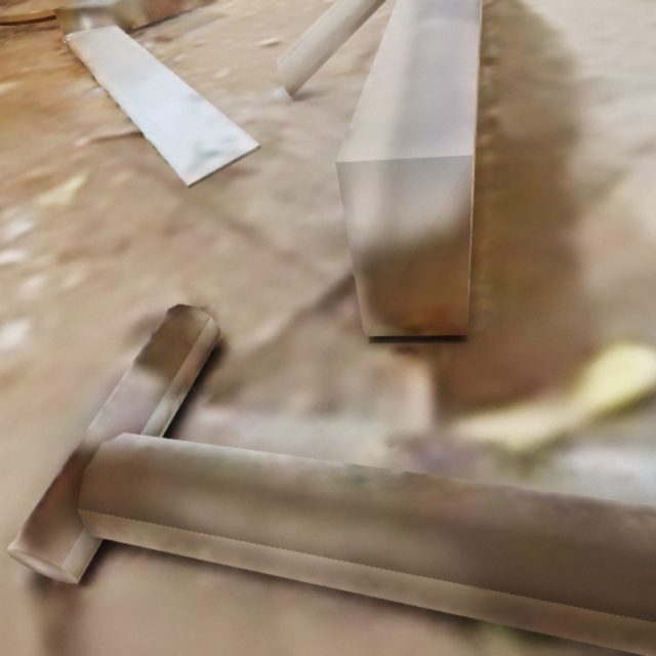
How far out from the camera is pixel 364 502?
12.1 centimetres

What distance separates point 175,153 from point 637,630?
270 mm

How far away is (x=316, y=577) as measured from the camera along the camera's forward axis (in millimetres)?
124

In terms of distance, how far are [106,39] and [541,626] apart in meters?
0.457

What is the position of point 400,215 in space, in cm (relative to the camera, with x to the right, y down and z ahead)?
(1.7, -2.7, 14.5)

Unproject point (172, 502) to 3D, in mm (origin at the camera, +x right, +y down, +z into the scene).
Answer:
(-34, 39, 133)

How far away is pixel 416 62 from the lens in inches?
6.97

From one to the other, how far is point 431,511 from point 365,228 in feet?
0.231

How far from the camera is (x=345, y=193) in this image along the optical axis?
144mm

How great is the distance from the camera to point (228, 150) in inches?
11.39

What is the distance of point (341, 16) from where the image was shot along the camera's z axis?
27.0 cm

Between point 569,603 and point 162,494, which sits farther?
point 162,494

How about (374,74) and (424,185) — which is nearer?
(424,185)

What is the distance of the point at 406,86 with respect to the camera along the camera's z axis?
164 mm

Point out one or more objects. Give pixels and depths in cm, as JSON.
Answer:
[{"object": "grey bar", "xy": [433, 158], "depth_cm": 13.1}, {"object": "thin rod", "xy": [342, 11], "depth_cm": 26.8}, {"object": "hammer", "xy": [579, 562], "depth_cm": 10.5}, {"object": "flat pale strip", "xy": [90, 24], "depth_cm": 44.8}]

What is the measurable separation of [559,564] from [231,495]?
0.216 feet

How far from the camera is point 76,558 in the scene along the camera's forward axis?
14.2 centimetres

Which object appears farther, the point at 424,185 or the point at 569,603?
the point at 424,185
